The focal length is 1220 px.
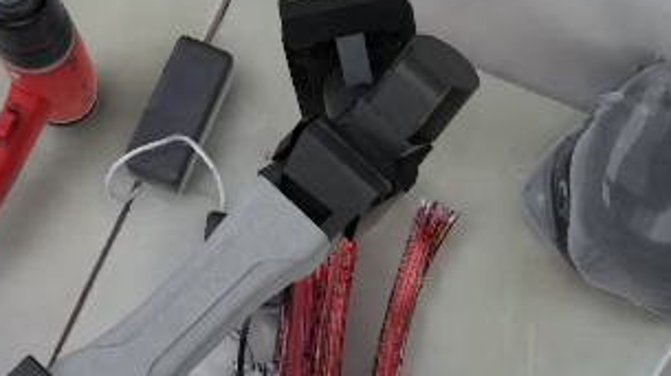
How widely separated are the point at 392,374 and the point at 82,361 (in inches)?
15.28

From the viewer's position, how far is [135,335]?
0.749 metres

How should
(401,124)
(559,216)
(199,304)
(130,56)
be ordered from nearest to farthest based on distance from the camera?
(199,304)
(401,124)
(559,216)
(130,56)

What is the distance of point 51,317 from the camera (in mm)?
1081

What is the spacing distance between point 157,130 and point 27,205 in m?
0.137

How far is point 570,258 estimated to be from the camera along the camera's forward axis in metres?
1.065

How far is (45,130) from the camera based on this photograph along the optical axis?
3.702ft

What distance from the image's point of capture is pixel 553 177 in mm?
1065

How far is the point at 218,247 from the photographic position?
77.6cm

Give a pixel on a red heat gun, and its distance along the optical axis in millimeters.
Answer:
(60, 51), 980 millimeters

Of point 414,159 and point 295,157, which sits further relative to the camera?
point 414,159

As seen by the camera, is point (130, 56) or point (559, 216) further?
point (130, 56)

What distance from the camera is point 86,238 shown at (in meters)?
1.102

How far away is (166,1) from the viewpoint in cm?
116.9

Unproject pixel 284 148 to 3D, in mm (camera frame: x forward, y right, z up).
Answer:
(820, -33, 26)

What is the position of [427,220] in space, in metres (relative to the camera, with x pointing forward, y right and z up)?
(1.105, 0.084, -0.030)

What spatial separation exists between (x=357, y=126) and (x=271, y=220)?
100 millimetres

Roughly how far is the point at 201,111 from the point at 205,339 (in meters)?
0.373
